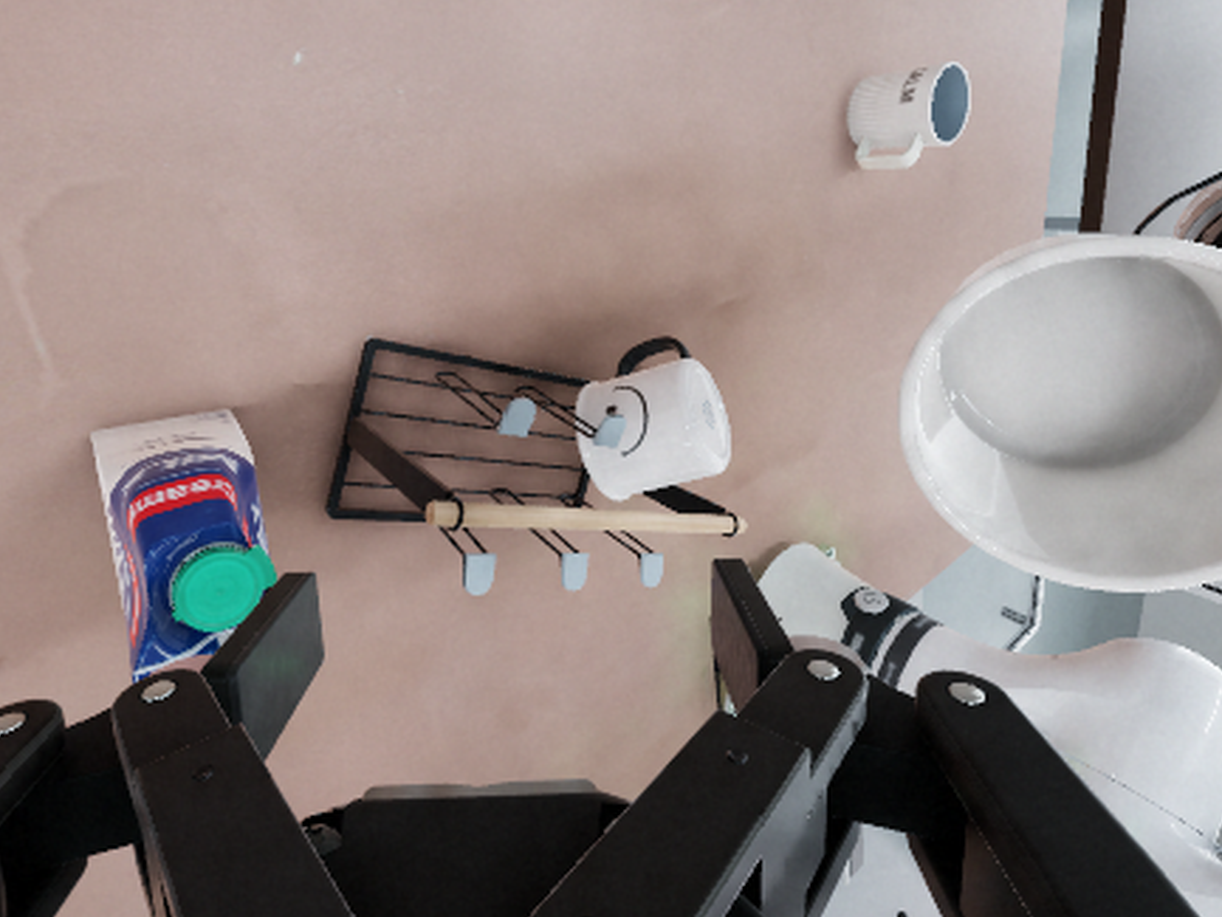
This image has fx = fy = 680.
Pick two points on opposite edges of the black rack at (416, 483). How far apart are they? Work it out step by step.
True size: about 29.5 cm
Opposite edges: (338, 448), (745, 530)
Size in the image = sqrt((745 - 338)^2 + (530 - 448)^2) = 415 px
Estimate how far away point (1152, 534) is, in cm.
19.3
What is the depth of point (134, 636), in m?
0.30
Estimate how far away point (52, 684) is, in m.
0.41
